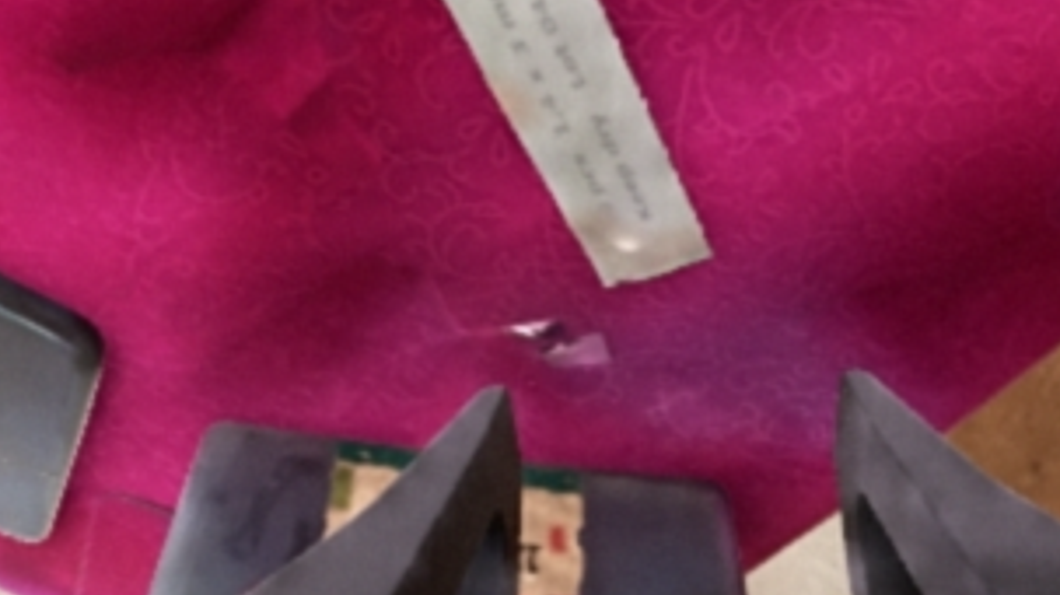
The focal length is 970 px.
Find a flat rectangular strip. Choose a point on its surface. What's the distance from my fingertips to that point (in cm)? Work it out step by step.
Where the fingertips would meet: at (676, 418), depth ≈ 11.7 cm
Flat rectangular strip: at (610, 180), depth ≈ 17.3 cm
Forward = object depth − fingertip depth = 17.3 − 11.7 = 5.6 cm
Right of the fingertips ≈ -1.1 cm
Down from the fingertips ≈ -3.2 cm
Straight-line distance = √(forward² + right² + down²) = √(5.6² + (-1.1)² + (-3.2)²) = 6.5 cm
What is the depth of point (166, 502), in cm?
25.0
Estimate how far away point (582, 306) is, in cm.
20.0
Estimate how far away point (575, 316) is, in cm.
20.2
